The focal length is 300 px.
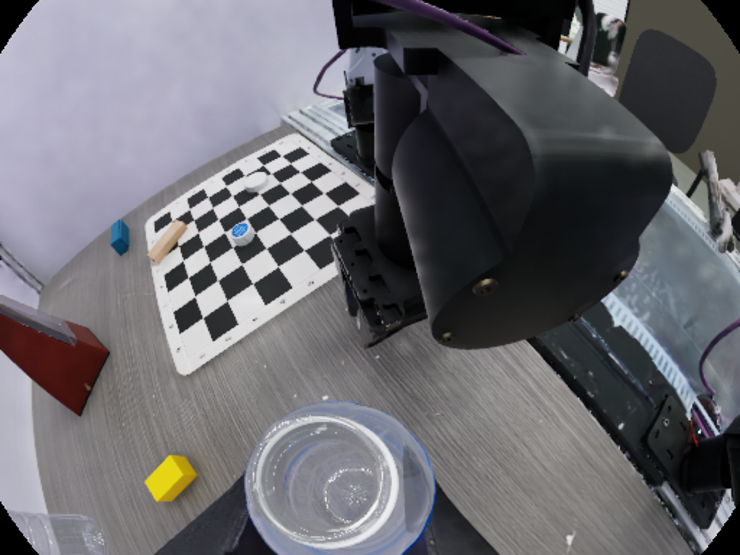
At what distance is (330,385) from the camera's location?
0.26 meters

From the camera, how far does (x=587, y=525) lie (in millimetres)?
153

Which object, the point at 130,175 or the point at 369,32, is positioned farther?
the point at 130,175

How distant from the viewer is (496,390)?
0.24 meters

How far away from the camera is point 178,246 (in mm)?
380

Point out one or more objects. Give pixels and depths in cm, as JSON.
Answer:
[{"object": "yellow block", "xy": [168, 474], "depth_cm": 19.0}, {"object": "tan wooden block", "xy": [164, 242], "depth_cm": 36.8}, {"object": "dark red metronome", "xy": [80, 364], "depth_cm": 24.2}, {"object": "clear bottle", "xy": [380, 473], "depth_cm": 4.4}, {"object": "blue block", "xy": [122, 231], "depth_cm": 38.5}]

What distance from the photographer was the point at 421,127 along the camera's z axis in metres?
0.07

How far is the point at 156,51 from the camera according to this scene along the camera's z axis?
1.061ft

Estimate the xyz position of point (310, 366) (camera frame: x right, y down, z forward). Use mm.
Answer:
(-58, 85, 273)

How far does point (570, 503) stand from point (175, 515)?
378 millimetres

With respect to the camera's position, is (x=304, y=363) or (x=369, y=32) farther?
(x=304, y=363)

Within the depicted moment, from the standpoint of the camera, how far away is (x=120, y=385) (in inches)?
10.40

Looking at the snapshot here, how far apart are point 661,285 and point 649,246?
73 mm

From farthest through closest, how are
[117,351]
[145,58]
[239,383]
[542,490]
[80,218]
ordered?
[80,218] > [145,58] > [117,351] > [239,383] > [542,490]

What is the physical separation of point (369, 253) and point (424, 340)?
0.14m

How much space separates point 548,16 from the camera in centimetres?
6.1

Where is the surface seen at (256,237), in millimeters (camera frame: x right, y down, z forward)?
(-149, -52, 371)

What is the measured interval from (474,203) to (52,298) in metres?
0.73
